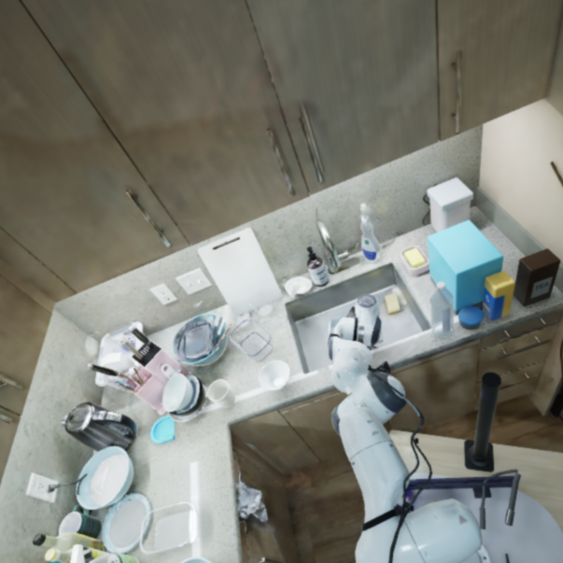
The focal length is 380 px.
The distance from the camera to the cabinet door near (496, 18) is 0.96 m.
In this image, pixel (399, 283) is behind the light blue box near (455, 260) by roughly 0.44 m.
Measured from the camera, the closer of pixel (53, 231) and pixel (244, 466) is pixel (53, 231).
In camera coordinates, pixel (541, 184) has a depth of 1.26 m.
